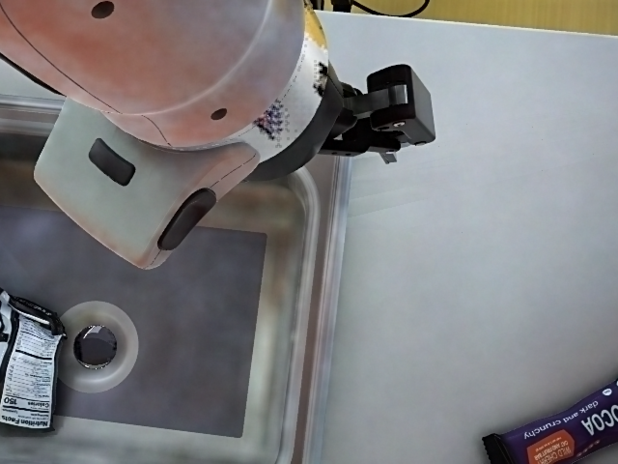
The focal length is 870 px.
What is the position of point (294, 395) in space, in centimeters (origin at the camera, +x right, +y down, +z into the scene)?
(-1.2, 13.9, 74.5)

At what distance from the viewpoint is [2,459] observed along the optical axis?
795 millimetres

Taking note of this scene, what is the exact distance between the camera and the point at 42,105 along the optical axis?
80.0cm

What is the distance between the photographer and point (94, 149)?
337mm

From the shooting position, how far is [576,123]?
2.578ft

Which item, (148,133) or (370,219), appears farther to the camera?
(370,219)

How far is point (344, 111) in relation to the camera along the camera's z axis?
415 mm

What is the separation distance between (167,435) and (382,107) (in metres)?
0.534

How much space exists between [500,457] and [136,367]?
36.4cm

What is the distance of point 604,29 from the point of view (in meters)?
1.709

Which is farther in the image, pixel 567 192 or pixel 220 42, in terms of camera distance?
pixel 567 192

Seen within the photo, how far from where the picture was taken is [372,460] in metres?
0.736

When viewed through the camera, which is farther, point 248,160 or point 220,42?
point 248,160

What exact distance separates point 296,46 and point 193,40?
0.230 ft

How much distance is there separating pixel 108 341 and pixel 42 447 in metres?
0.118

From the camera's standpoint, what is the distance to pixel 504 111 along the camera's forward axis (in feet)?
2.592

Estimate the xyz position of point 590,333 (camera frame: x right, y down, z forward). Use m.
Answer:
(0.240, 0.086, 0.750)
